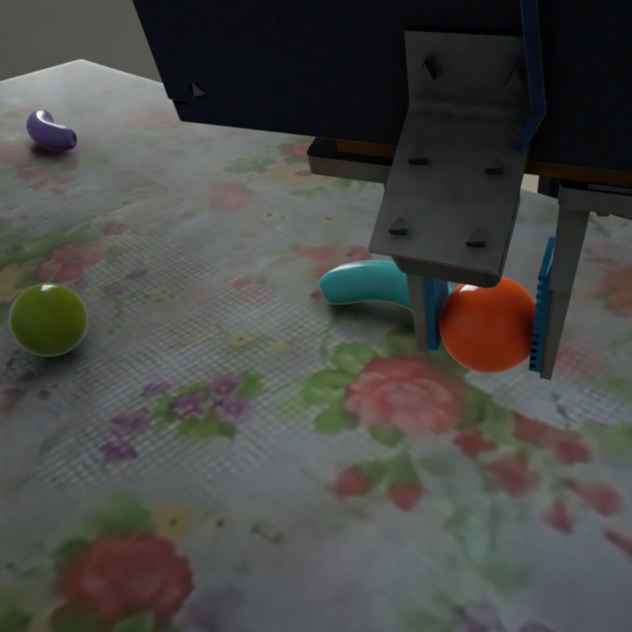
Depth comparison between the spot at pixel (586, 119) and the green ball at pixel (39, 307): which is farther? -> The green ball at pixel (39, 307).
What's the depth to the spot at pixel (490, 392)? Answer in centimeters. -> Roughly 29 cm.
Figure out whether the spot at pixel (259, 3) or the spot at pixel (436, 438) is nearer the camera. -> The spot at pixel (259, 3).
I'd like to know which is nearer the camera: the spot at pixel (604, 148) or the spot at pixel (311, 405). -> The spot at pixel (604, 148).
What is the distance between the green ball at pixel (39, 307) and the spot at pixel (604, 148), measured point to point? Answer in centimeters. -> Roughly 24 cm.
How far is the spot at pixel (153, 392) from me, looking through this camera? Answer in centimeters. -> Roughly 30 cm.
